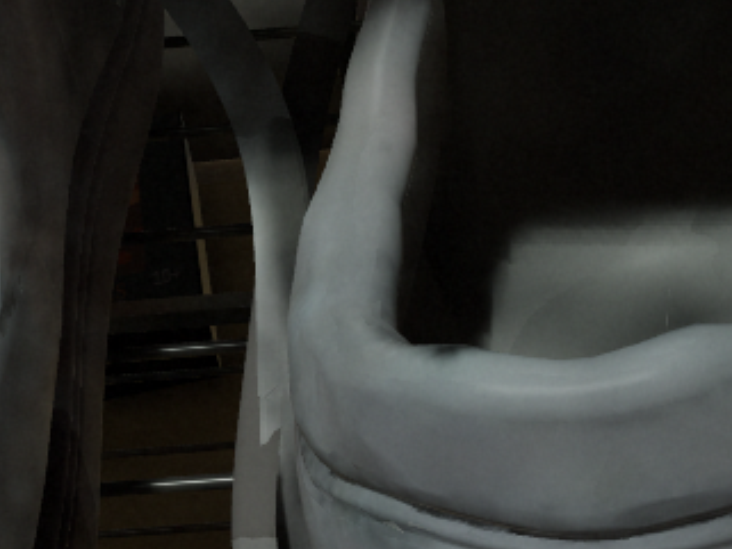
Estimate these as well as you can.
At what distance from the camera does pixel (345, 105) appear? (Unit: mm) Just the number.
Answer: 256
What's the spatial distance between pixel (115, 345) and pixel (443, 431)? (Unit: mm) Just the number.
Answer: 722
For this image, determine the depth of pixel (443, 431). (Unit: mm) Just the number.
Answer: 200
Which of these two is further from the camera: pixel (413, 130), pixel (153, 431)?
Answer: pixel (153, 431)
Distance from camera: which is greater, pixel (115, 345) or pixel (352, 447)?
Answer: pixel (115, 345)
